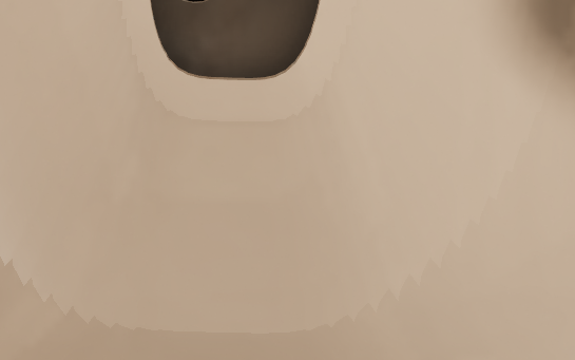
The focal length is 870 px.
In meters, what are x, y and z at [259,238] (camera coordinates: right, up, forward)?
(-0.003, -0.006, 0.094)

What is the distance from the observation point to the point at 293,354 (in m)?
0.095

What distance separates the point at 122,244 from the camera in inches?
3.64

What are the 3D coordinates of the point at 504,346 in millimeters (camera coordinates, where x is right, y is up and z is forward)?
(22, -17, 92)

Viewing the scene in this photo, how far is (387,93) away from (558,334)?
0.098 ft

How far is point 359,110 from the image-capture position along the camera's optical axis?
92 mm

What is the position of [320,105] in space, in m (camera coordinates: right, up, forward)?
(0.003, 0.008, 0.093)

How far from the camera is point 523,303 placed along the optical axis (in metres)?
0.091

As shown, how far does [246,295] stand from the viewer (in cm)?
9.5

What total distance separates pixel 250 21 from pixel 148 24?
0.033 m

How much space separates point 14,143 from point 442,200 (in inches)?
1.74

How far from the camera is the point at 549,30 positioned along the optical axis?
0.278ft

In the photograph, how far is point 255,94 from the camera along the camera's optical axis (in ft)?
0.306

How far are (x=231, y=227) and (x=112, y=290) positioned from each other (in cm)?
1.5

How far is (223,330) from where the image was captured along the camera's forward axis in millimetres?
94

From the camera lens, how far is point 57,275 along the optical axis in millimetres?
91

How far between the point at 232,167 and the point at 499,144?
0.089ft
